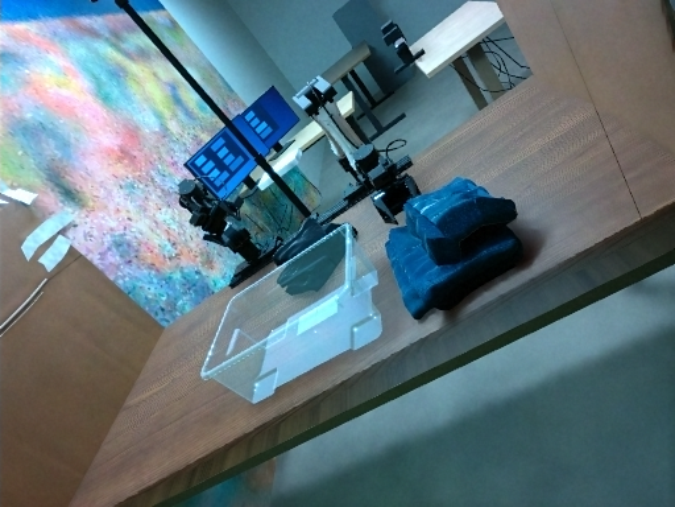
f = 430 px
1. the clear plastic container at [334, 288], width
41.1 cm
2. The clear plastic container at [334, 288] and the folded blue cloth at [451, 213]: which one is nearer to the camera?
The folded blue cloth
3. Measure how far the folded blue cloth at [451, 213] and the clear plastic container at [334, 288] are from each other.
43.0 cm
